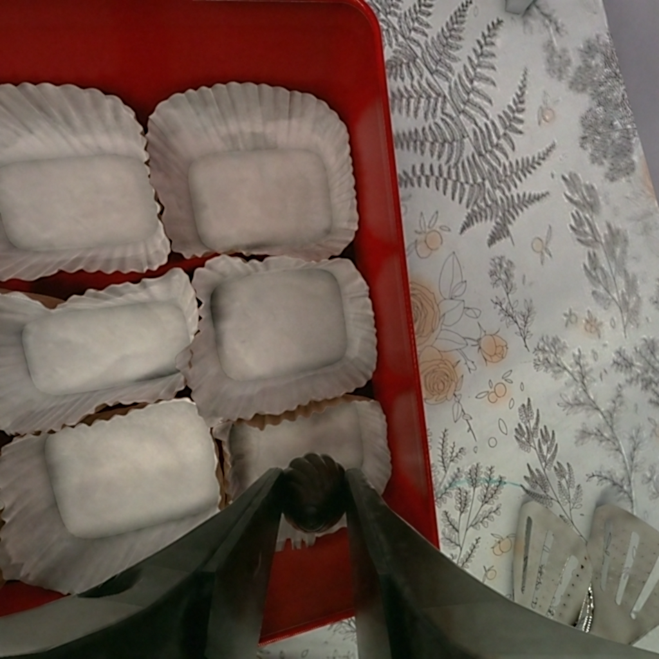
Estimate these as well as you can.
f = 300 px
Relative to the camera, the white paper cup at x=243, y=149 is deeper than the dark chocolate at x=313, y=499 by 38 mm.
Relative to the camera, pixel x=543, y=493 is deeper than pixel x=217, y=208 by 49 mm.
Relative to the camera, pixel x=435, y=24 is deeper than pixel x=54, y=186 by 26 mm.
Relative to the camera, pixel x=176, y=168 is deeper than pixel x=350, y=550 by 34 mm.
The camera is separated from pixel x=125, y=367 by 143 mm.
